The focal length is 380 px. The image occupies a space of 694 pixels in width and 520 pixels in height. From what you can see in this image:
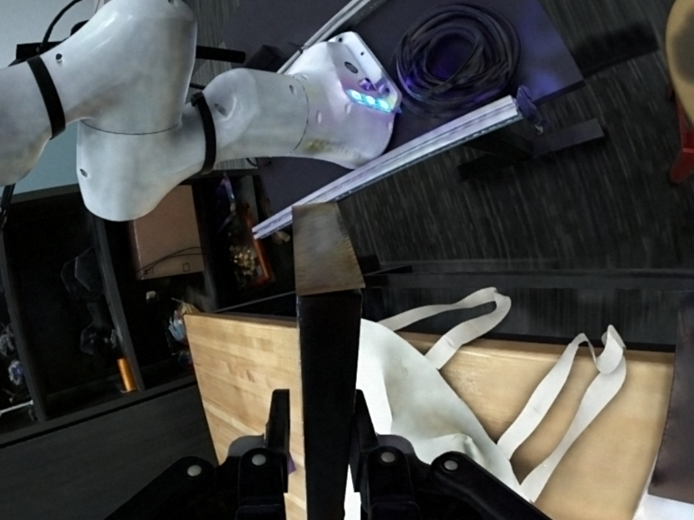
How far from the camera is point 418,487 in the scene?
0.306 feet

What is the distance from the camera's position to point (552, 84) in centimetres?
36.3

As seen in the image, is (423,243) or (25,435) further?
(423,243)

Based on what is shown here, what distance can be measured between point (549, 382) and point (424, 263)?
132.3 cm

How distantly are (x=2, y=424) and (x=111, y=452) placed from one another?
1.570ft

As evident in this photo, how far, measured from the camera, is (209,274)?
4.609 feet

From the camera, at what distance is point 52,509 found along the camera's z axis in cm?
78.0

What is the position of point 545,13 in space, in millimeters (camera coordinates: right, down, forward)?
(239, -294, 342)

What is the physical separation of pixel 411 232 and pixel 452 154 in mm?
392

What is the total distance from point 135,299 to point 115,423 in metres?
0.641

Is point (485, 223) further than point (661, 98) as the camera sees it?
Yes

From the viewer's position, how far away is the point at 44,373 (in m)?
1.181

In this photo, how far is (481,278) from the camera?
3.500 feet

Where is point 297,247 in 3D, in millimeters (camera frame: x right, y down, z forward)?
(-20, -5, 150)

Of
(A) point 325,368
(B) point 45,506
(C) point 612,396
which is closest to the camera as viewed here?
(A) point 325,368

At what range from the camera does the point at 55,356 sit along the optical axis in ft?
4.021

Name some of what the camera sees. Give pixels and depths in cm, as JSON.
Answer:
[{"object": "black box", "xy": [337, 311], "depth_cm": 10.9}, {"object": "carton", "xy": [159, 230], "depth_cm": 123.9}]

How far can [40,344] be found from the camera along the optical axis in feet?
3.885
